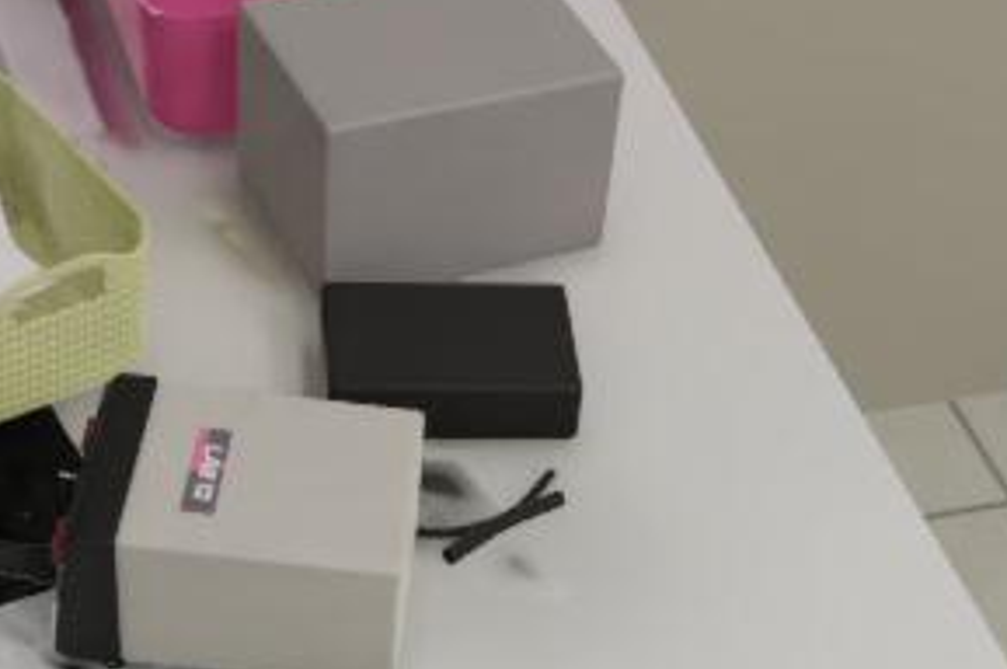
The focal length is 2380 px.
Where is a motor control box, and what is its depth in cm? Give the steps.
Location: (308, 486)
Opposite edges: (157, 665), (194, 383)
Size in the image = sqrt((194 - 157)^2 + (665 - 383)^2) = 284 px
Physical size: about 12.2 cm
Distance from the camera = focal length * physical size / size in the image = 2380 * 12.2 / 284 = 102.2 cm
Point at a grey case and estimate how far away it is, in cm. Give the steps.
Location: (444, 95)
Opposite edges: (237, 157), (623, 93)
Size in the image = sqrt((623 - 237)^2 + (157 - 93)^2) = 391 px
Physical size: about 20.4 cm
Distance from the camera = focal length * physical size / size in the image = 2380 * 20.4 / 391 = 124.2 cm
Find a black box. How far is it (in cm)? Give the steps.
Location: (500, 374)
Opposite edges: (321, 360), (578, 360)
Size in the image = 578 - 321 = 257 px
Physical size: about 12.1 cm
Distance from the camera = focal length * physical size / size in the image = 2380 * 12.1 / 257 = 112.1 cm
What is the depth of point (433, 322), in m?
1.14
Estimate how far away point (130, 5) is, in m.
1.24
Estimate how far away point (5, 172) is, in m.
1.18
